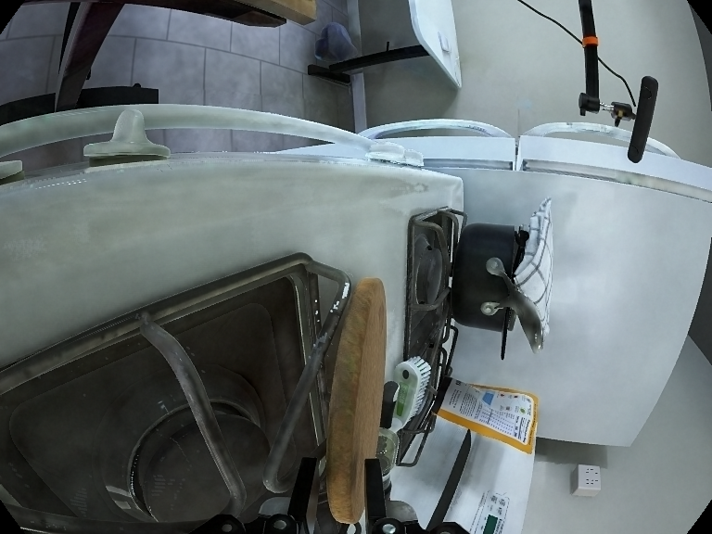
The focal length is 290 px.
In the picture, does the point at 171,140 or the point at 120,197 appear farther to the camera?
the point at 171,140

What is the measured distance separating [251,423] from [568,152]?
0.644m

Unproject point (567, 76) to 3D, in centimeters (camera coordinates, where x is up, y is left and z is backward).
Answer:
(105.4, -117.3, -107.5)

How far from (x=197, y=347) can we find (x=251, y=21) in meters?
0.497

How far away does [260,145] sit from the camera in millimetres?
1194

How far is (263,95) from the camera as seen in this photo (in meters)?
1.142

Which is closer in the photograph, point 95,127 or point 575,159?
point 95,127

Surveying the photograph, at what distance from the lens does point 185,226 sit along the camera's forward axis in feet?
0.342

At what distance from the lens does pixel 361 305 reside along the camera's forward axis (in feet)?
0.499

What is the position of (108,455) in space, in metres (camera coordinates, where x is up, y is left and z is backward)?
(-0.091, 0.120, -0.084)

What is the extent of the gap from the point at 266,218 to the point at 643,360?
31.85 inches

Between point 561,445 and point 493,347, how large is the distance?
0.507 meters

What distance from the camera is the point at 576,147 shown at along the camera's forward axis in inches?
16.87

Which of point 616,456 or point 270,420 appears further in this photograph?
point 616,456

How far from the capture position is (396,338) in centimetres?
34.2

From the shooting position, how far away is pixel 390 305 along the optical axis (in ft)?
1.021

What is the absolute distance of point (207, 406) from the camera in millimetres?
80
